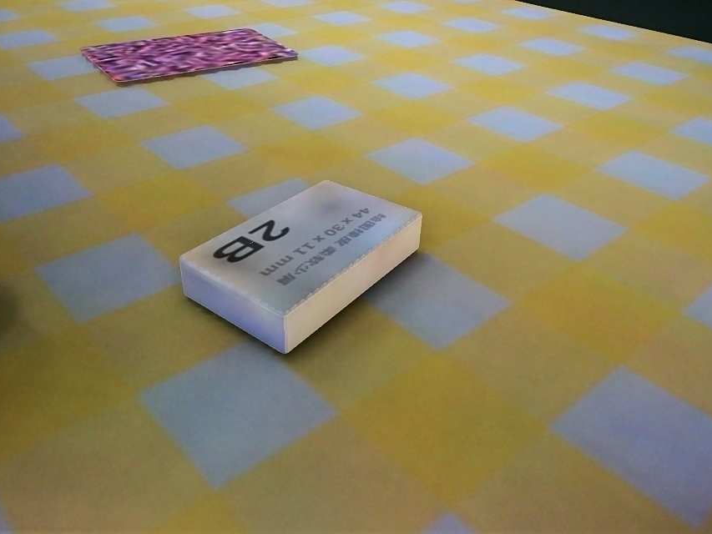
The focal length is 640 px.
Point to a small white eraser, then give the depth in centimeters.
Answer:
(265, 294), 13.0 centimeters

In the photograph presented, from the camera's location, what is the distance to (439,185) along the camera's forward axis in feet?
0.653

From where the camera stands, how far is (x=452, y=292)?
6.00 inches

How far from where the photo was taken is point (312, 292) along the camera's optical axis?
131 mm

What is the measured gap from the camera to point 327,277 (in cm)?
13.6

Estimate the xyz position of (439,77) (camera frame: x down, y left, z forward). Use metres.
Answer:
(-0.086, -0.038, 0.289)

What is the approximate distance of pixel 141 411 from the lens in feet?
0.387

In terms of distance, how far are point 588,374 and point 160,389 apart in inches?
3.37

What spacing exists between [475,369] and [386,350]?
0.061ft

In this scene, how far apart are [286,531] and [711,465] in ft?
0.246

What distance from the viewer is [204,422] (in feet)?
0.382

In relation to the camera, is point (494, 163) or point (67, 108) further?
point (67, 108)

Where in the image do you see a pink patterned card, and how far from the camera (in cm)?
[179,52], 30.0 cm

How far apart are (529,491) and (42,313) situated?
108 mm

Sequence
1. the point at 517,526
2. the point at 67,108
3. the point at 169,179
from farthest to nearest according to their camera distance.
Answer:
1. the point at 67,108
2. the point at 169,179
3. the point at 517,526

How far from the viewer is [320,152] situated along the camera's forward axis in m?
0.217

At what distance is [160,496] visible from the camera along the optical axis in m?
0.103

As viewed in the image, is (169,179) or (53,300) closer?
(53,300)

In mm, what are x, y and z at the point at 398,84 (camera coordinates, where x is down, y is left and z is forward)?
(-80, -19, 278)
